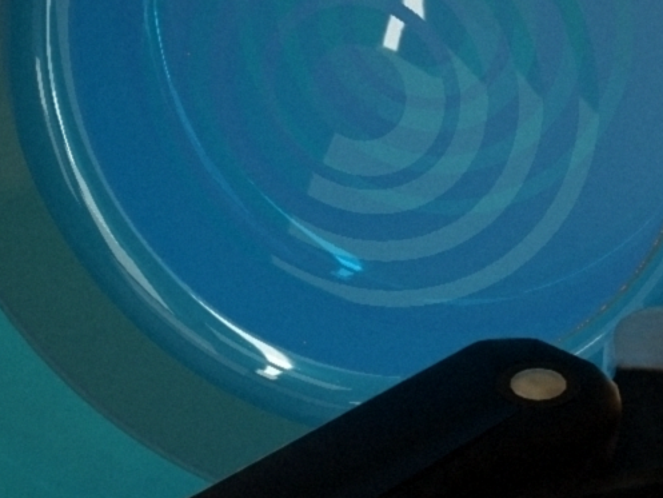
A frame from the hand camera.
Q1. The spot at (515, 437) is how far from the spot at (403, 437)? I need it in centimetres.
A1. About 0.8 cm, straight-line.

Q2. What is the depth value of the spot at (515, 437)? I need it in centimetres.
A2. 10.8 cm.

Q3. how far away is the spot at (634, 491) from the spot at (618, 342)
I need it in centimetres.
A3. Around 2.1 cm.

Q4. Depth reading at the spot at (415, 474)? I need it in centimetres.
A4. It's 10.4 cm away.

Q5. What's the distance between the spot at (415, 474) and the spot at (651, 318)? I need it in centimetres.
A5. About 3.9 cm, straight-line.

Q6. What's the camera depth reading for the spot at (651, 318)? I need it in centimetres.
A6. Roughly 13.4 cm from the viewpoint.

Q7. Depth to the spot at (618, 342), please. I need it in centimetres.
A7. I'd say 13.1 cm.

